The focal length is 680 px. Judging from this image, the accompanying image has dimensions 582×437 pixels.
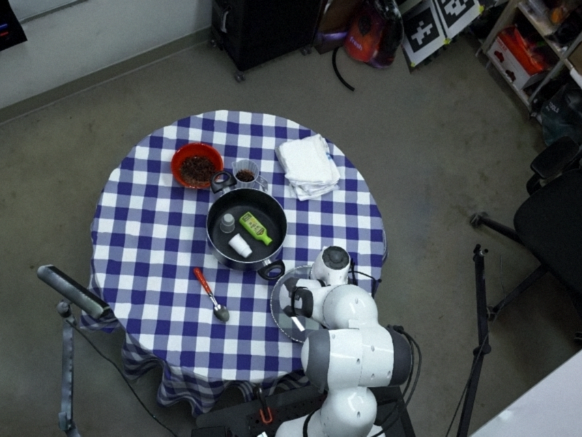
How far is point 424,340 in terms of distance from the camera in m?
2.862

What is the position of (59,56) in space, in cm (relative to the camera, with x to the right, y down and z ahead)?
(-96.6, -67.7, 287.7)

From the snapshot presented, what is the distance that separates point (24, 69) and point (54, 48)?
0.491 ft

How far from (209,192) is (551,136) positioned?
1740 millimetres

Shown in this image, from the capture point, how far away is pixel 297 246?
7.116 feet

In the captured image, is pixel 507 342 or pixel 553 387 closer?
pixel 553 387

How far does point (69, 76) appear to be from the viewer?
3019mm

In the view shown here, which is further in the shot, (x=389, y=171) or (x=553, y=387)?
(x=389, y=171)

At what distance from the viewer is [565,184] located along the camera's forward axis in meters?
2.709

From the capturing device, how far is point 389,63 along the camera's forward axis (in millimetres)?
3302

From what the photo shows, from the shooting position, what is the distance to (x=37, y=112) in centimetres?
307.3

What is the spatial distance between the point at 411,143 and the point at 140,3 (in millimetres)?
1369

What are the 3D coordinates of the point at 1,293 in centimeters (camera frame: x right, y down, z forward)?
(-114.6, 29.9, 273.4)

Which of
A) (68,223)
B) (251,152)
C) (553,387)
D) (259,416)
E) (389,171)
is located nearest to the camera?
(259,416)

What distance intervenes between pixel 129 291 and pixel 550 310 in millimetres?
1886

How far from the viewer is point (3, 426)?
8.340 ft

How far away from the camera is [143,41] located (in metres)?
3.093
